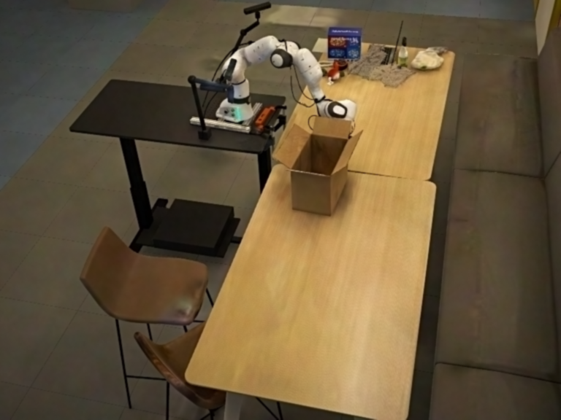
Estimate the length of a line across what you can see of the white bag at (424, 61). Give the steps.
True span ≈ 21.2 cm
Edge pixels: (411, 61), (443, 61)
Span in the image = 443 - 411 = 32 px
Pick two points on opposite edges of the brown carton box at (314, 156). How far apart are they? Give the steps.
True span ≈ 52.7 cm
Edge pixels: (297, 210), (327, 117)
Span in the image = sqrt((327 - 297)^2 + (210 - 117)^2) = 98 px
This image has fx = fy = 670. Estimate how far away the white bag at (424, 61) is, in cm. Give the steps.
Distance = focal length * true span / span in the image = 670 * 21.2 / 32 = 443.9 cm
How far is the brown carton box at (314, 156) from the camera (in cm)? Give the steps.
Distance = focal length * true span / span in the image = 670 * 52.7 / 98 = 360.3 cm
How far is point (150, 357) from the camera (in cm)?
285.9
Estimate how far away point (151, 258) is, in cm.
362.1
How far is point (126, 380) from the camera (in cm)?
368.3
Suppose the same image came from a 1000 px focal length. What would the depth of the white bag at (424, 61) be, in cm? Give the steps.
Distance = focal length * true span / span in the image = 1000 * 21.2 / 32 = 662.5 cm
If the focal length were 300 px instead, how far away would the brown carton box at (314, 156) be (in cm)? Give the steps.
Distance = focal length * true span / span in the image = 300 * 52.7 / 98 = 161.3 cm
